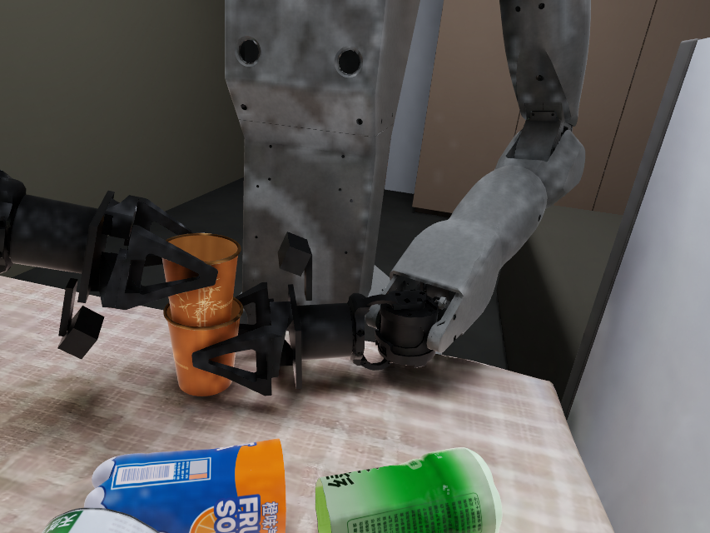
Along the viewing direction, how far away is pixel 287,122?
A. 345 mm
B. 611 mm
B
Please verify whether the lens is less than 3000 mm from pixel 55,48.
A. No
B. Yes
B
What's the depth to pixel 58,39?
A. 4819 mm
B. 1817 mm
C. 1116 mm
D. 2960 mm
B
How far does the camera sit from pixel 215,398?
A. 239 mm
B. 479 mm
B
